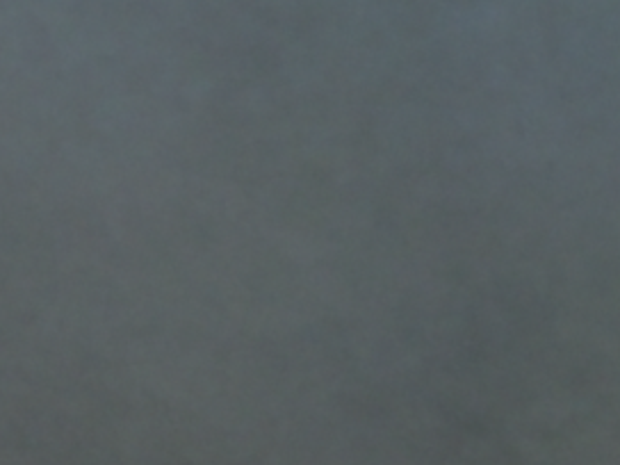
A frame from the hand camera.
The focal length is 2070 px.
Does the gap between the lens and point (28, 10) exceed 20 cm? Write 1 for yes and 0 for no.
1
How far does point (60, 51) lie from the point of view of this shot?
25.9 cm
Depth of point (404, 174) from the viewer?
26.3 cm
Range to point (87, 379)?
29.3 cm
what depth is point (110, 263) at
27.9 cm
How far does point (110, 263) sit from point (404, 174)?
4.3 cm
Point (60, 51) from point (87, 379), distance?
5.5 cm
